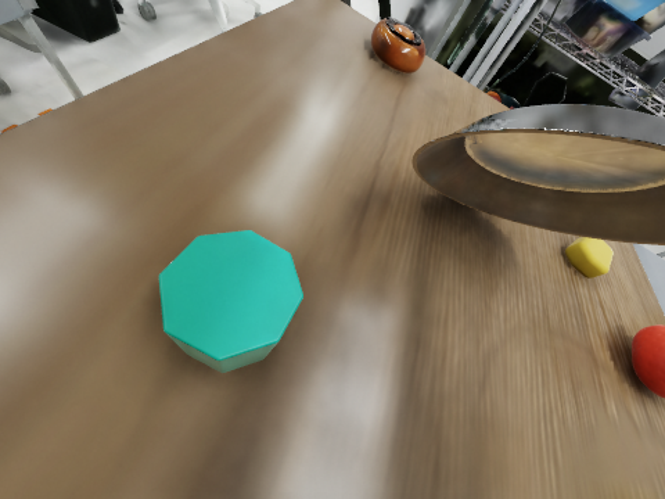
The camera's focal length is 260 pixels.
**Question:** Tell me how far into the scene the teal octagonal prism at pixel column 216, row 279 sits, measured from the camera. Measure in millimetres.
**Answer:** 73 millimeters

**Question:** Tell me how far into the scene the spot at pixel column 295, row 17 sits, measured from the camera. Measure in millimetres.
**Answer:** 261 millimeters

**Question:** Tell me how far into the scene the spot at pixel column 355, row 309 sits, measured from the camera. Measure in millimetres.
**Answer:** 128 millimeters

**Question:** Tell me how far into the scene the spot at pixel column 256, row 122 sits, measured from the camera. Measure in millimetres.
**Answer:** 169 millimeters

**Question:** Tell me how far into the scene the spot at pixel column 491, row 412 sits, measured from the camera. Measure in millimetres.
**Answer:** 125 millimeters

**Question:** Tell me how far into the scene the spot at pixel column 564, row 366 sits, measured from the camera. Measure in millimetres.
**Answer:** 155 millimeters

